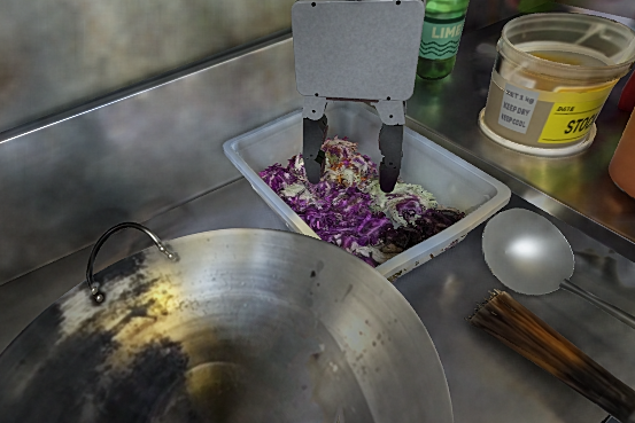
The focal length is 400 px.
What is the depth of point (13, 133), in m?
0.600
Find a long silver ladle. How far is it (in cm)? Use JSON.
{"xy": [521, 247], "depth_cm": 61.3}
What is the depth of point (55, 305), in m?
0.508
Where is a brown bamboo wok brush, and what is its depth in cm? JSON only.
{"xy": [599, 385], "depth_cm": 44.1}
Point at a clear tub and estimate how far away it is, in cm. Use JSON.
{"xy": [583, 68], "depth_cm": 49.7}
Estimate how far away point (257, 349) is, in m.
0.533
